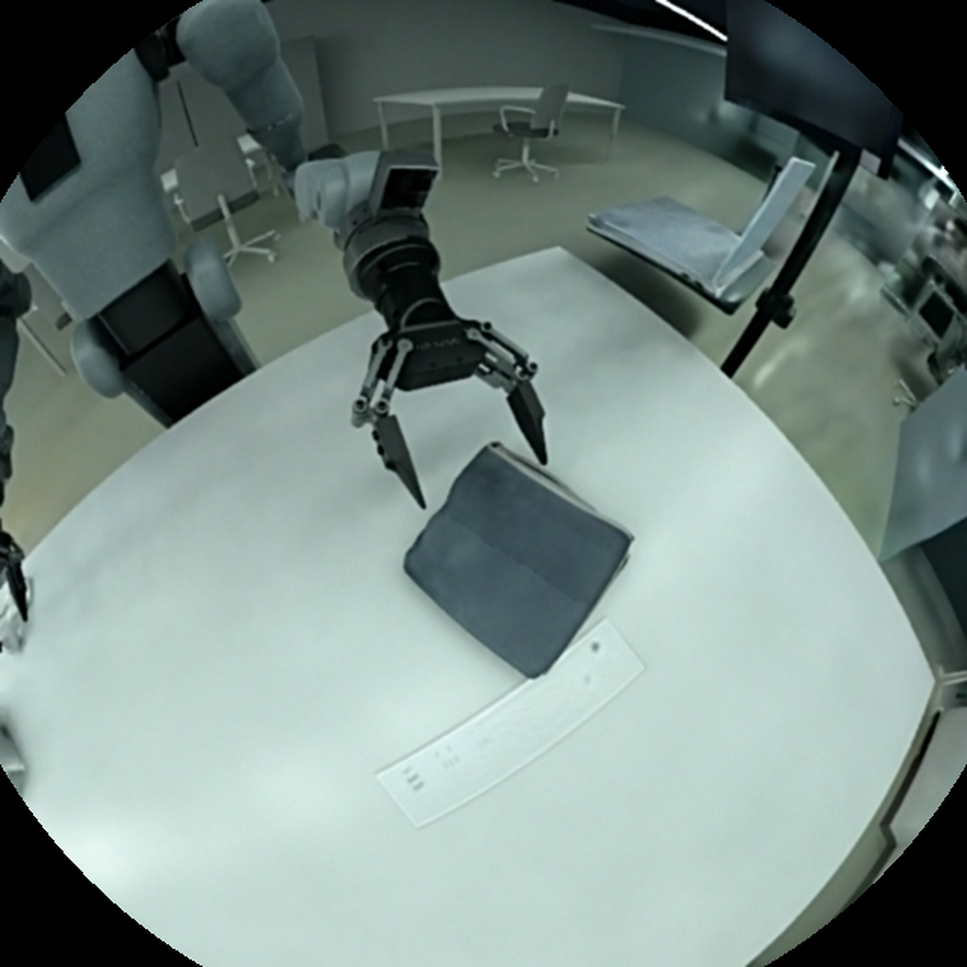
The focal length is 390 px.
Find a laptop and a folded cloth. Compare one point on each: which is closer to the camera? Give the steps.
Laptop: at (638, 222), depth ≈ 53.1 cm
Folded cloth: at (550, 574), depth ≈ 33.7 cm
Comparison: 33.7 < 53.1
Answer: folded cloth
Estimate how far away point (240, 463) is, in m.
0.444
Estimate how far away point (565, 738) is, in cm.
31.5
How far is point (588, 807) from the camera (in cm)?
28.0
